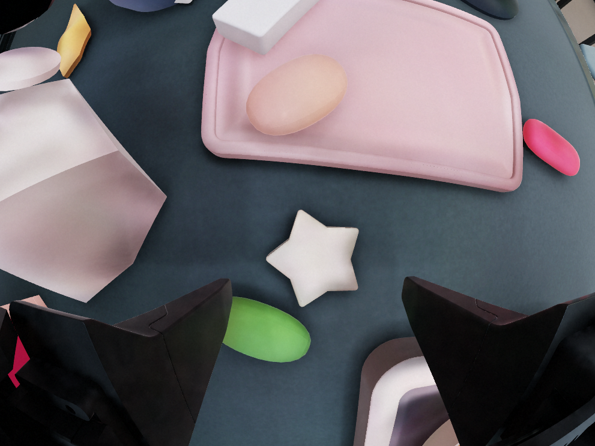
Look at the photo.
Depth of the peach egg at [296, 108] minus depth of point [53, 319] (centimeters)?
9.1 centimeters
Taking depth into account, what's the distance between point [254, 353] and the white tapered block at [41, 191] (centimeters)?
12.8 centimeters
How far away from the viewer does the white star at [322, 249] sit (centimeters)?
14.7 centimeters
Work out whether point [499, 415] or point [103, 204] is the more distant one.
Point [103, 204]
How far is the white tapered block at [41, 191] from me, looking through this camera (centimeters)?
6.6 centimeters
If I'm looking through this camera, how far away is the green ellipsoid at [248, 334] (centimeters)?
13.5 centimeters
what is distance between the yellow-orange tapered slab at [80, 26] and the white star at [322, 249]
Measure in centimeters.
28.2 centimeters
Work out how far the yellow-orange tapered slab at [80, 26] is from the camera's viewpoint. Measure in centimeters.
14.4 centimeters
